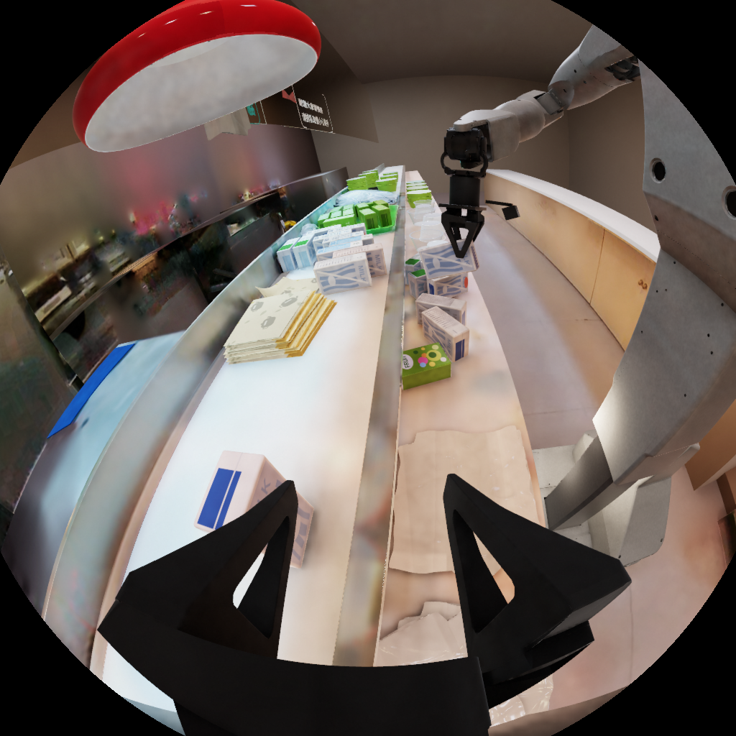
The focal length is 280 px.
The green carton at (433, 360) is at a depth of 0.49 meters.
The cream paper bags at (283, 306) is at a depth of 0.48 meters.
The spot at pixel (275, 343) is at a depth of 0.42 meters.
